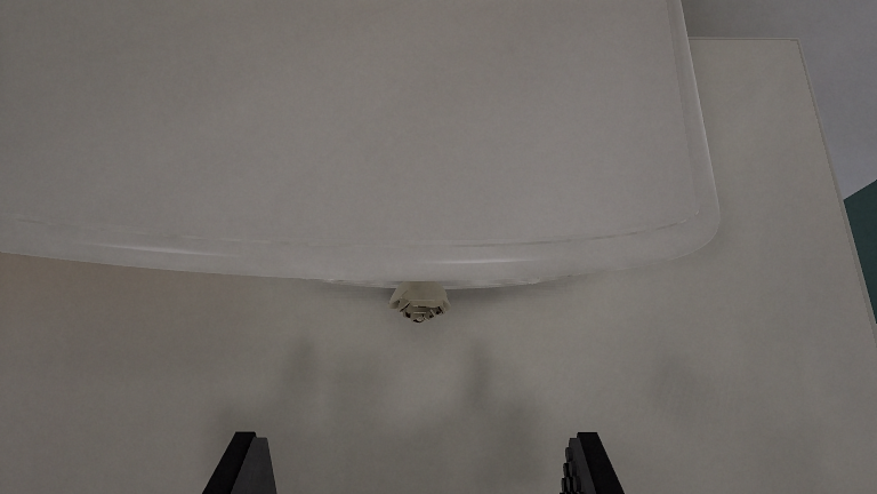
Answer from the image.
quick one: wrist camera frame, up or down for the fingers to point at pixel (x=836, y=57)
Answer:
For pointing at pixel (x=836, y=57), the required shift in the wrist image is up.
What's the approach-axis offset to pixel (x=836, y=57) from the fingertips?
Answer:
For the fingertips to be even with pixel (x=836, y=57), the arm must advance 29.0 centimetres.
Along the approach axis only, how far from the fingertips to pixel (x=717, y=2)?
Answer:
The along-axis distance from the fingertips to pixel (x=717, y=2) works out to 26.5 centimetres.
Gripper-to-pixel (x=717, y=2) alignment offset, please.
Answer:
You point straight at pixel (x=717, y=2) after moving 17.6 centimetres to the right and 9.2 centimetres up.
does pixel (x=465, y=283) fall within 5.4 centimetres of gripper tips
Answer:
no
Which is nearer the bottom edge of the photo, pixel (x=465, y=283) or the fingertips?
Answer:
The fingertips are closer to the bottom edge than pixel (x=465, y=283).
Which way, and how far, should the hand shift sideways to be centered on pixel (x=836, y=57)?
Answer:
Centering the tool tip on pixel (x=836, y=57) calls for a sideways translation of 27.6 centimetres to the right.
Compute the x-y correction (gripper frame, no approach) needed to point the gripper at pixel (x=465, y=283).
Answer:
To center pixel (x=465, y=283) on the tool axis, the gripper moves 1.7 centimetres to the right and 1.5 centimetres down.
